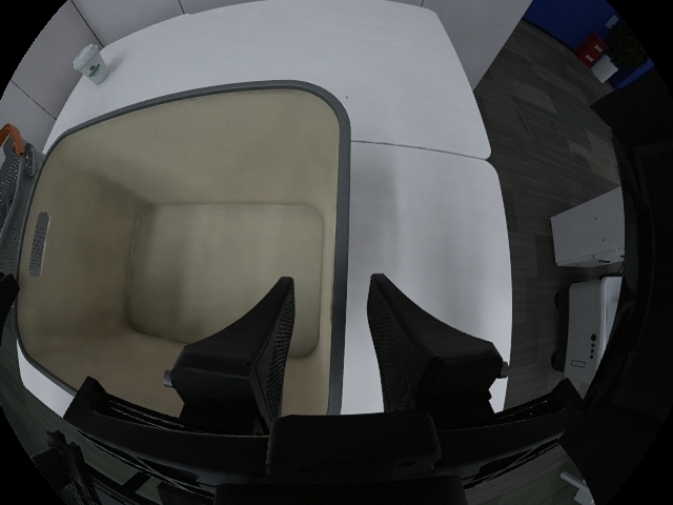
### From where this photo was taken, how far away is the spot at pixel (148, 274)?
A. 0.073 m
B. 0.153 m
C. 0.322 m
C

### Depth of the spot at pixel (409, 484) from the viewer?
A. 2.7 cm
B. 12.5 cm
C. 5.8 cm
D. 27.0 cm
A

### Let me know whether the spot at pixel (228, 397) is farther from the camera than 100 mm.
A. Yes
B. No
B

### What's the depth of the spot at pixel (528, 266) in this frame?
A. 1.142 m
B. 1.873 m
A

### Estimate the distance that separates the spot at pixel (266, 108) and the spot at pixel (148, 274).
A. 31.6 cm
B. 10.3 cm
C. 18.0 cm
A

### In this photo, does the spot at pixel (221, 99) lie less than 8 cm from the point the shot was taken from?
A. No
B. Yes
A

